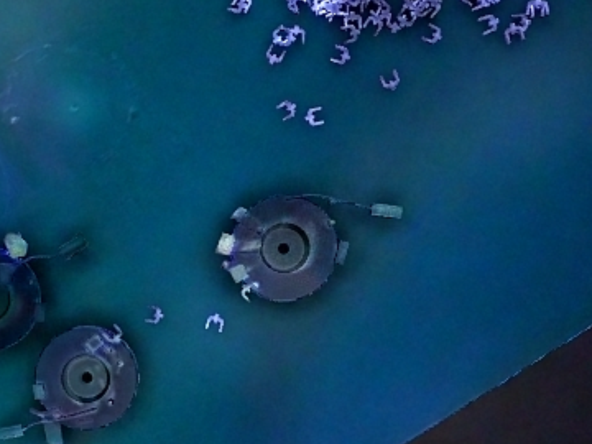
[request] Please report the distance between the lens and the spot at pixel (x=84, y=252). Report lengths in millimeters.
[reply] 233 millimeters.
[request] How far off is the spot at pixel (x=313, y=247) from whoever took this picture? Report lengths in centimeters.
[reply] 24.0 centimeters.
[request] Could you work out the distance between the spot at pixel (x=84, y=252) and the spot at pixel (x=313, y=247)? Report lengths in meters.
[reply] 0.091 meters.
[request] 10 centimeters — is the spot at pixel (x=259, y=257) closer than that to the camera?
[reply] No.
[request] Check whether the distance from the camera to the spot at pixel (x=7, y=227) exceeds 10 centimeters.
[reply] Yes.
